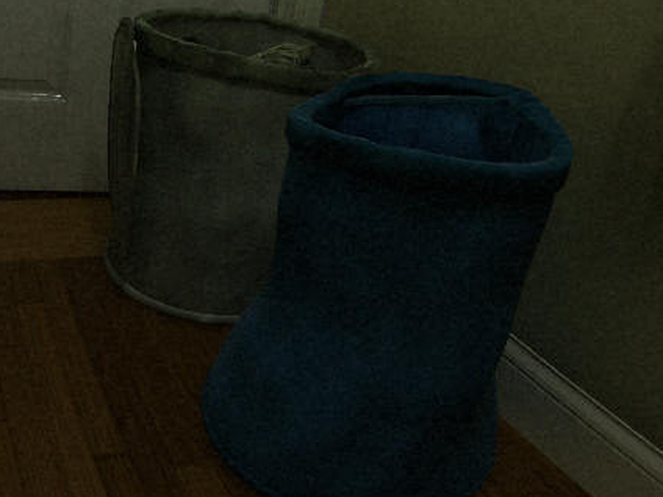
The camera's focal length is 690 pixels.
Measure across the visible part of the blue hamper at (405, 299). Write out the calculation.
Physical size ~ 29.0 cm
Edge pixels: (272, 265), (511, 327)
Size in pixels = sqrt((511 - 272)**2 + (327 - 265)**2) = 247 px
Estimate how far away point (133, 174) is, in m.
0.979
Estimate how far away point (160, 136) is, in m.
1.063
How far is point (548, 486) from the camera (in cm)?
93.5
